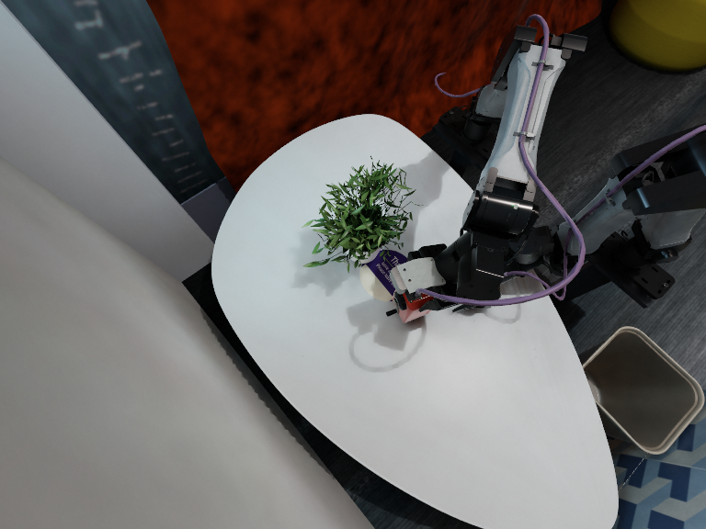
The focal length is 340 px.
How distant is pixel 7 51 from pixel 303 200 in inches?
21.24

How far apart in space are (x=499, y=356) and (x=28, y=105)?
92.3cm

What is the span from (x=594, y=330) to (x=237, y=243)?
105.3 centimetres

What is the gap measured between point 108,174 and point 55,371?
1.731 feet

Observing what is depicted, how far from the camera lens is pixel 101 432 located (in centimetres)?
26.7

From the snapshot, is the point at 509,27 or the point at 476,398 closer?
the point at 476,398

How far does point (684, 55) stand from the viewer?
133.3cm

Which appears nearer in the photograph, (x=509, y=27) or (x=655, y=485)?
(x=655, y=485)

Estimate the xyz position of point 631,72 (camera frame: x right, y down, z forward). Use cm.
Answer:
(116.9, -80.9, 143.1)

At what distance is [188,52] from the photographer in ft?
2.001

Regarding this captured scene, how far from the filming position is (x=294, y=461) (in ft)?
2.204

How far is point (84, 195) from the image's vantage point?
662 mm

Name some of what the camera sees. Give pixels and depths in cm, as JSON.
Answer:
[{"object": "green plant", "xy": [358, 237], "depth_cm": 62.3}, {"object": "beige waste bin", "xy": [663, 391], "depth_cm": 78.6}]

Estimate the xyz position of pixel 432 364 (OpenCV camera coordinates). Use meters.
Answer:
(0.165, 0.208, 0.708)

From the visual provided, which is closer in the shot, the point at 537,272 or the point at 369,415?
the point at 369,415

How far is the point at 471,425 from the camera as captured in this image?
2.182ft

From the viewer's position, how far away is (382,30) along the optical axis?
2.884 ft

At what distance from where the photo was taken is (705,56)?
133.3cm
